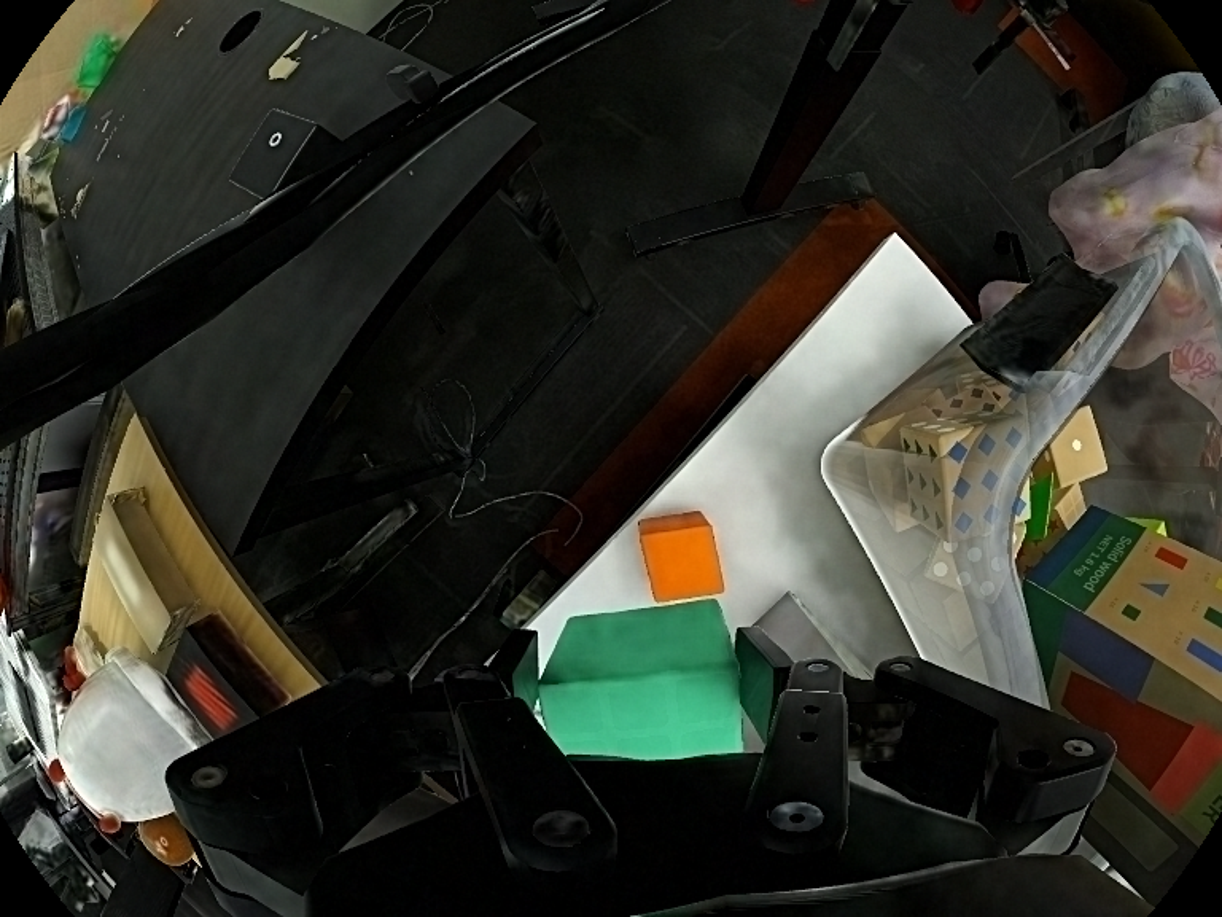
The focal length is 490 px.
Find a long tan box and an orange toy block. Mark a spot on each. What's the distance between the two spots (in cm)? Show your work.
Long tan box: pixel (143, 572), depth ~ 32.0 cm
Orange toy block: pixel (678, 567), depth ~ 35.6 cm
Gap across the image ~ 52.4 cm
Depth gap = 35.6 - 32.0 = 3.6 cm
Total distance = sqrt(gap across the image**2 + depth gap**2) = sqrt(52.4**2 + 3.6**2) = 52.5 cm
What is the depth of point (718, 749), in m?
0.12
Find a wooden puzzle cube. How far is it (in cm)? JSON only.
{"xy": [925, 437], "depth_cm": 20.9}
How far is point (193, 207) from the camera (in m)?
0.35
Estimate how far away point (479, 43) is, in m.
1.02
